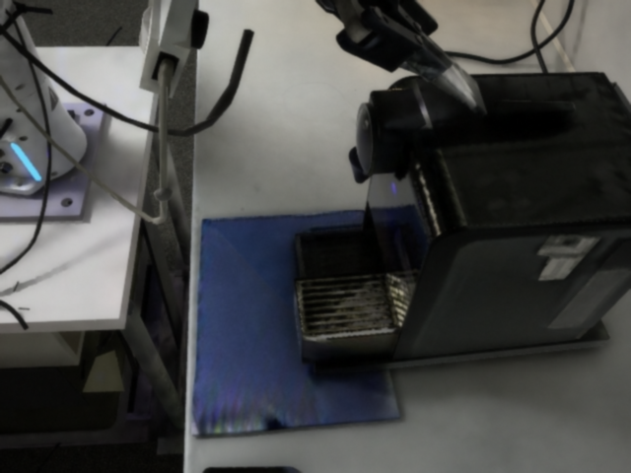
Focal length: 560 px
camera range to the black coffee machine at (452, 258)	41 cm
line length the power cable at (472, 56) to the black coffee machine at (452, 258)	56 cm
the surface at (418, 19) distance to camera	40 cm
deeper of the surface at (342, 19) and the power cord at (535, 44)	the power cord at (535, 44)
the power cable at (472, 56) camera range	86 cm
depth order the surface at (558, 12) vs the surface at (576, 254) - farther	the surface at (558, 12)
